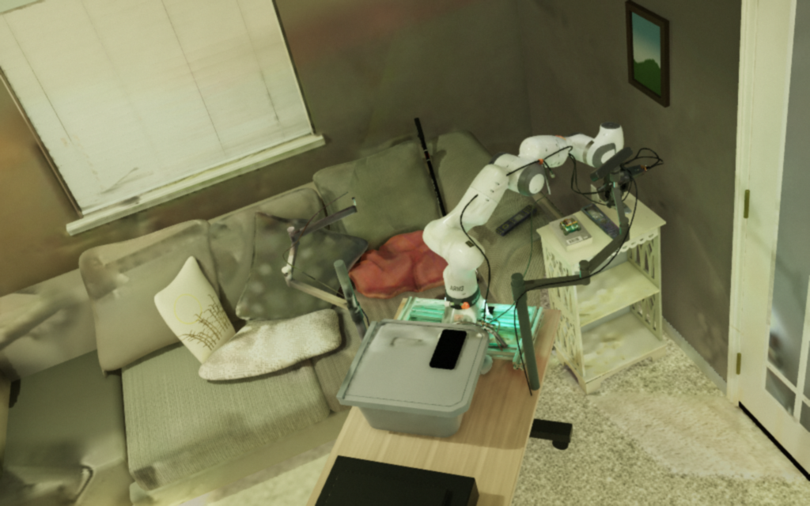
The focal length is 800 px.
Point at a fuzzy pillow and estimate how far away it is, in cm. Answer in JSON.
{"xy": [288, 344], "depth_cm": 339.3}
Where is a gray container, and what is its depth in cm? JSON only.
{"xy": [443, 395], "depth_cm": 239.6}
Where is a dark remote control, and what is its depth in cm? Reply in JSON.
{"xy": [520, 220], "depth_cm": 335.1}
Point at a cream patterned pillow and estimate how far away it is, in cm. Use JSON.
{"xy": [202, 334], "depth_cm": 342.8}
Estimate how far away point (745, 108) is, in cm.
245.2
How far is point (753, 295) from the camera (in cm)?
281.5
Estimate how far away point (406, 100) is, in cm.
399.1
